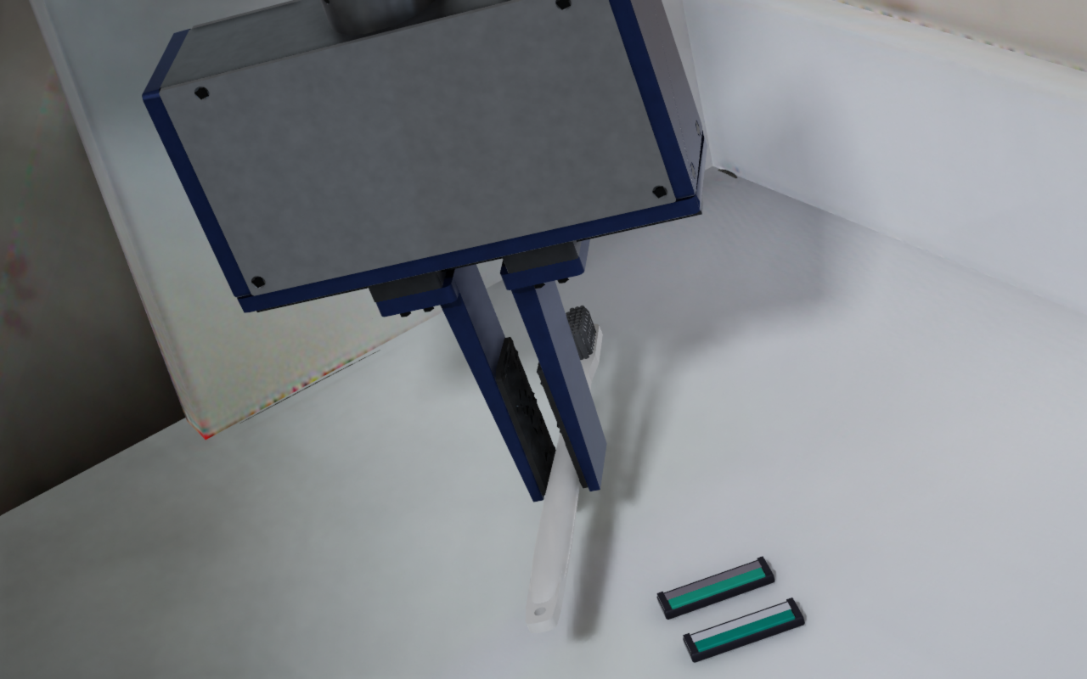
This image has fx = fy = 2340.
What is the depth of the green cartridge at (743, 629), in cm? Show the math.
Actual span ≈ 3.8 cm
Edges: (687, 649), (799, 610)
Apparent span = sqrt((799 - 687)^2 + (649 - 610)^2) = 119 px
Depth = focal length * actual span / apparent span = 2340 * 3.8 / 119 = 74.7 cm
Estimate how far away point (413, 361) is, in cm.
96.0
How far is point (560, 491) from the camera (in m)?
0.781
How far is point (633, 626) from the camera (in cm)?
77.2
